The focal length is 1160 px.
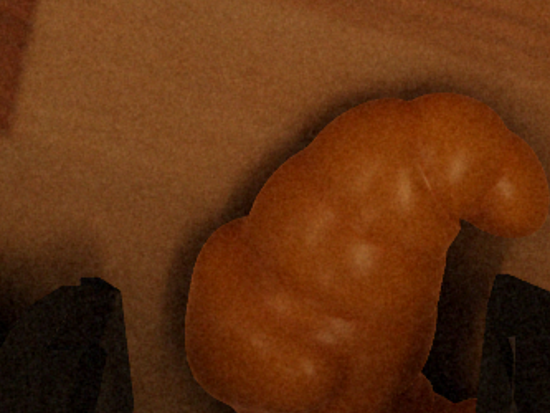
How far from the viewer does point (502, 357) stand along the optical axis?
0.141m

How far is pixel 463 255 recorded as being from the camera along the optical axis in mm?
168

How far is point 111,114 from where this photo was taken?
16.0 cm

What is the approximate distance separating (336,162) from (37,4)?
44mm

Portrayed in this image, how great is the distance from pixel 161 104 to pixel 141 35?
0.034 ft

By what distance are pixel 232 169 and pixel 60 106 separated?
0.082 ft

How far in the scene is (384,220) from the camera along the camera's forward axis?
144mm

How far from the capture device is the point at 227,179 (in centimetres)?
16.4

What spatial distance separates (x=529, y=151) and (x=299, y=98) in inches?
1.25

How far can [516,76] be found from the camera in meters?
0.153

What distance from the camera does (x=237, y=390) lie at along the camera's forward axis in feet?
0.506

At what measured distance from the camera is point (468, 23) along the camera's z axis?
15.0cm

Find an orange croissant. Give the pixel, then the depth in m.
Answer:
(275, 296), 0.151 m

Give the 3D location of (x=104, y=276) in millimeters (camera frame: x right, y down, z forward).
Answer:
(-25, 10, 174)

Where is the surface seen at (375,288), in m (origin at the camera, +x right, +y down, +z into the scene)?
(0.013, 0.010, 0.147)
